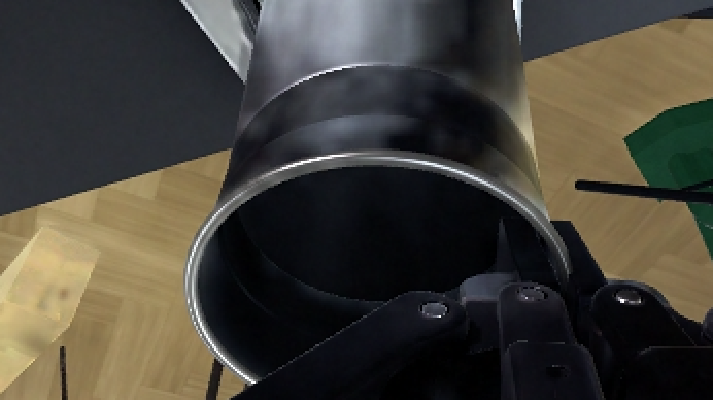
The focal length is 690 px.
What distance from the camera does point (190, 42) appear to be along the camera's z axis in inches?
15.50

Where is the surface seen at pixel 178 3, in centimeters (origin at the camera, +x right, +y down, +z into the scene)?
(-9.6, -10.6, 37.9)

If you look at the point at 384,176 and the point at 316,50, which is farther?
the point at 384,176

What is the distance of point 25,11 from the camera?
15.14 inches

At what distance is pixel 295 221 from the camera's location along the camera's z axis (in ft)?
0.70

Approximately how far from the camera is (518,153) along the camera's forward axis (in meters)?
0.15

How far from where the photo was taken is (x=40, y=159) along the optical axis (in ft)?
1.47

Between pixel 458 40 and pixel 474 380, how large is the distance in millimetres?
84

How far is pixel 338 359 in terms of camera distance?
104mm

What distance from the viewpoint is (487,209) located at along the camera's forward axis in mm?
209

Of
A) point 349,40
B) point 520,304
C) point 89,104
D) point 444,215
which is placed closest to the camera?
point 520,304

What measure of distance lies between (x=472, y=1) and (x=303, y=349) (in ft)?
0.34

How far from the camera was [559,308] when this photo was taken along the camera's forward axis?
0.12 metres

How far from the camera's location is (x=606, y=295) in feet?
0.40

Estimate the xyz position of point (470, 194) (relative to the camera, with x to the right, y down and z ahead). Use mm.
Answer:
(38, -2, 223)

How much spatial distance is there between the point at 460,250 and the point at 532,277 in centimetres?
7.2

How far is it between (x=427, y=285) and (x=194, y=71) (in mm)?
254

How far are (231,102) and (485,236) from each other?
0.832ft

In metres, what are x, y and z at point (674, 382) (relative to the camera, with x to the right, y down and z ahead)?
(0.044, 0.025, 0.092)

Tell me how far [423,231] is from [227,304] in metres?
0.08

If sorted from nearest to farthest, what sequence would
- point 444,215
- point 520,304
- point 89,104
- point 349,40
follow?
point 520,304 → point 349,40 → point 444,215 → point 89,104

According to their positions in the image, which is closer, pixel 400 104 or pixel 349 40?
pixel 400 104
